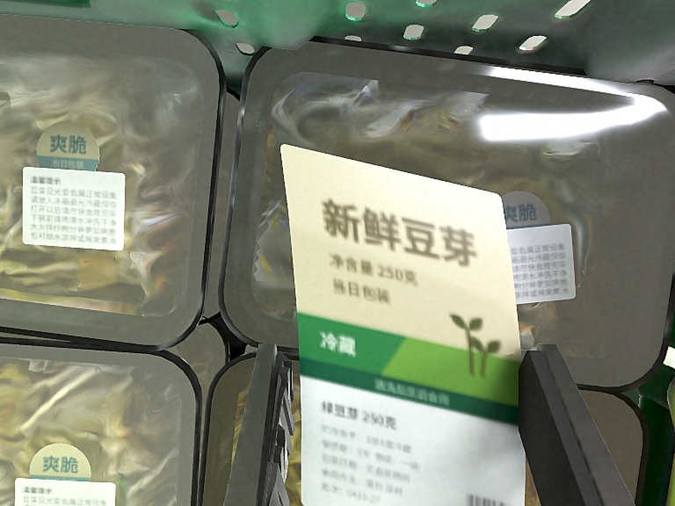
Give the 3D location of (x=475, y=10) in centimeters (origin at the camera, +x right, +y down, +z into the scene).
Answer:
(4.8, -8.4, 16.4)

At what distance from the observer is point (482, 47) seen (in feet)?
0.647

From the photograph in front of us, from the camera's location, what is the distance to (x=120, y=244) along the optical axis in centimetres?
18.4

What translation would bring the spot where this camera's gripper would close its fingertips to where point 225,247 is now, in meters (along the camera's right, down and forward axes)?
(-0.061, -0.031, 0.077)

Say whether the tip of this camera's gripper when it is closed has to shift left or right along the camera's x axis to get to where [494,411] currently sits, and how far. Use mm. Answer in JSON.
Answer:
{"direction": "right", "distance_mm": 21}

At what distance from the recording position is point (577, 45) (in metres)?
0.178

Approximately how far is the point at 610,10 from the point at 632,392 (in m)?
0.166

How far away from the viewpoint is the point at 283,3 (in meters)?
0.146

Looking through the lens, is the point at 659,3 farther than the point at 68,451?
No

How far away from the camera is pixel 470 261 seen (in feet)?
0.371

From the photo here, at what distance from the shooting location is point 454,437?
0.113 metres

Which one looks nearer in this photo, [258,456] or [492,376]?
[258,456]

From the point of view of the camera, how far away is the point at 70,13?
171 mm

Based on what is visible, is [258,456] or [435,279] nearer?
[258,456]

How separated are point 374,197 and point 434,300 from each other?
0.094 feet

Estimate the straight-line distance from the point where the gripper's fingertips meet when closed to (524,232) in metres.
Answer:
0.101

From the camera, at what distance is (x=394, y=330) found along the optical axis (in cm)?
11.2

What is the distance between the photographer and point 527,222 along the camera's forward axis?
0.187m

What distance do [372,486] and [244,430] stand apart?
4.1 cm

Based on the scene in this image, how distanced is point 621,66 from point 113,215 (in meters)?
0.199

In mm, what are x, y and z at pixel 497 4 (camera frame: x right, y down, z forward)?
(54, -83, 158)

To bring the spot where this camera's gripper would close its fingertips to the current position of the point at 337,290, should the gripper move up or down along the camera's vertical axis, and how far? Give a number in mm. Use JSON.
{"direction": "up", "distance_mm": 20}

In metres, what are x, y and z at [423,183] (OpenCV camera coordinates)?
(0.021, -0.017, 0.114)

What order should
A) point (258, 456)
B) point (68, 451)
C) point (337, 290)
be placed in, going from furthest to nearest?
point (68, 451)
point (337, 290)
point (258, 456)

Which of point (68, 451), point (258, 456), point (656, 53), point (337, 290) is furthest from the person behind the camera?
point (68, 451)

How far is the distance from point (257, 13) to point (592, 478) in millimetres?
157
